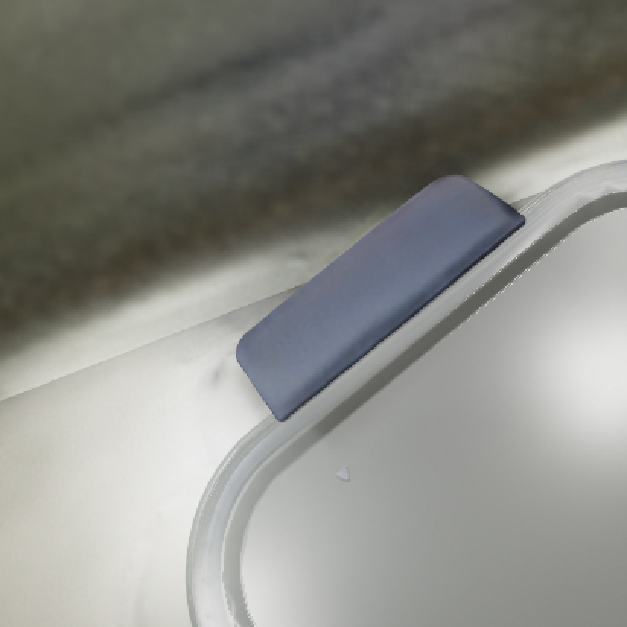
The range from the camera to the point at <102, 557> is sixteen centimetres.
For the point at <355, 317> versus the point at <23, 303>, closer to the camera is the point at <355, 317>.
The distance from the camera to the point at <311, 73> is sixteen centimetres.
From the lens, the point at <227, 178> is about seventeen centimetres away.
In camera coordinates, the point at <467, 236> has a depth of fifteen centimetres.
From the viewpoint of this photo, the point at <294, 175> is seventeen centimetres away.
